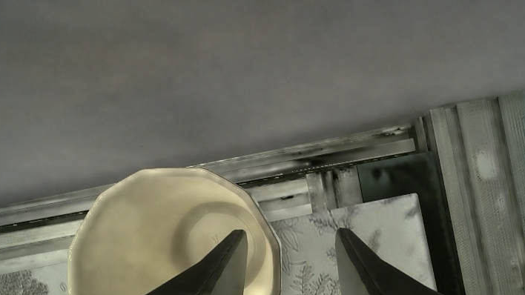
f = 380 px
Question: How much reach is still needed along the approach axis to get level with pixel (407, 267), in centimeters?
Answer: Still 4.1 cm.

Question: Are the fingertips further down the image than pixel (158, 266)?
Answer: No.

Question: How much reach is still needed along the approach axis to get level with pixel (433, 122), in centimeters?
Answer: Still 12.5 cm.

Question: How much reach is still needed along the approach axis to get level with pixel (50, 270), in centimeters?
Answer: Still 3.9 cm.

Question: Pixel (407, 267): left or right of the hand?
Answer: Right, I think.

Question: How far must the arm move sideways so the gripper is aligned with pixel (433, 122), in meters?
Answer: For pixel (433, 122): 0.102 m to the right.

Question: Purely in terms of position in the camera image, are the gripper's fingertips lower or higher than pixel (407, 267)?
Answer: In the camera image, the gripper's fingertips appear higher than pixel (407, 267).

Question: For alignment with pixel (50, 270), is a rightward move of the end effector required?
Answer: no

